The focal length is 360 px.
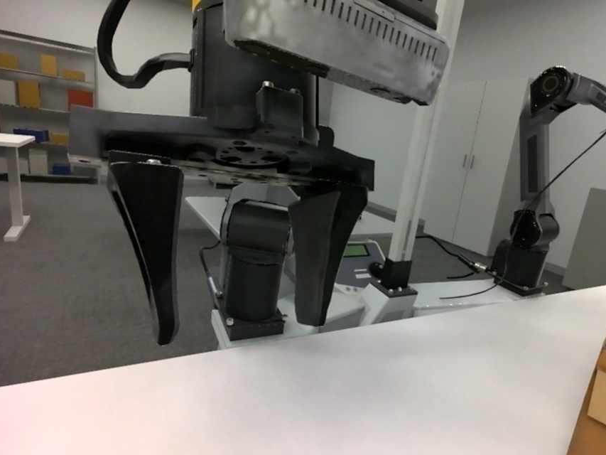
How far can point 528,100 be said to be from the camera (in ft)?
2.292

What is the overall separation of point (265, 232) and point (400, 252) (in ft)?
1.024

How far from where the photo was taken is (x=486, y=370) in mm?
463

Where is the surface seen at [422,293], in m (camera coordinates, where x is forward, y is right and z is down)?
(0.845, 0.287, 0.157)

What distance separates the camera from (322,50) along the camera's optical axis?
0.367 feet

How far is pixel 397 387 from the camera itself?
1.363 feet

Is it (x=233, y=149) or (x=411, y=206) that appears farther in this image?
(x=411, y=206)

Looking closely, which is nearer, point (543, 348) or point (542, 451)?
point (542, 451)

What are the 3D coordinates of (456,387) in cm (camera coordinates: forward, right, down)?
(42.3, 18.5, 19.3)

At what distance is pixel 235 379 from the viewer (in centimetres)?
40.7

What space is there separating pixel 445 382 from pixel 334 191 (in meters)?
0.366

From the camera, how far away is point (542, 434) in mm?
361

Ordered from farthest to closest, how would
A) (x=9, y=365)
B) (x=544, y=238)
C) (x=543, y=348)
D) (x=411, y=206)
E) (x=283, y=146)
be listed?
(x=9, y=365) > (x=544, y=238) > (x=411, y=206) > (x=543, y=348) > (x=283, y=146)

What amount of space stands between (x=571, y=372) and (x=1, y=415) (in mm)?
651

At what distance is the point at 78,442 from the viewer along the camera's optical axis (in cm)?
31.5

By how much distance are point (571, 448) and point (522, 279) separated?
0.486 meters

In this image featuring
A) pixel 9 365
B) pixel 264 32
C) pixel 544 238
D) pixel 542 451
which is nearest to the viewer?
pixel 264 32

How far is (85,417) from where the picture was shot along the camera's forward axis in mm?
341

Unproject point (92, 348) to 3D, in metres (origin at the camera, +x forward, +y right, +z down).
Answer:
(1.664, -0.930, 0.533)

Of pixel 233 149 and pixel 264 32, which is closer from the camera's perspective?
pixel 264 32

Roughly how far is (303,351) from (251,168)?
0.332m

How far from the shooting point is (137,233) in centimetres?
13.7

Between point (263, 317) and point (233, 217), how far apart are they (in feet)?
0.456
